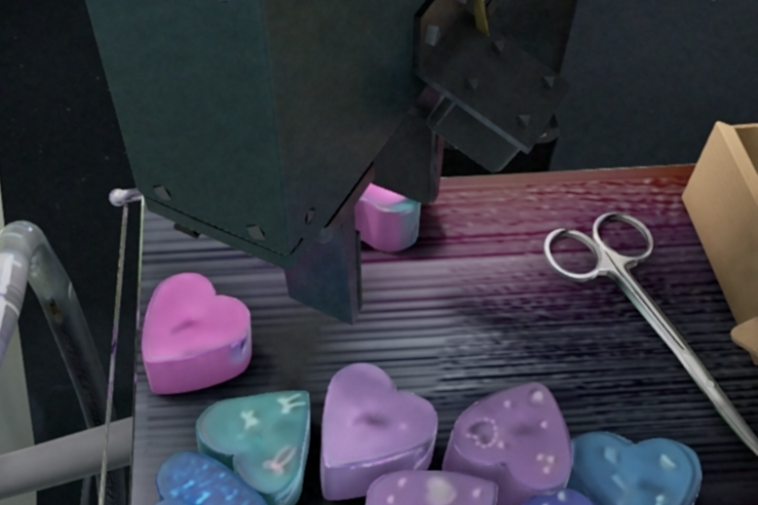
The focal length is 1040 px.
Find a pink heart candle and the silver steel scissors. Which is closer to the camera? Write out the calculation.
Pink heart candle: pixel (204, 355), depth ≈ 37.0 cm
Silver steel scissors: pixel (605, 261), depth ≈ 41.3 cm
Depths: 37.0 < 41.3
Closer: pink heart candle
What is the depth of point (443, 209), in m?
0.44
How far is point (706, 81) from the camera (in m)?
2.08
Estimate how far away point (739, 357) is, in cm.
38.7
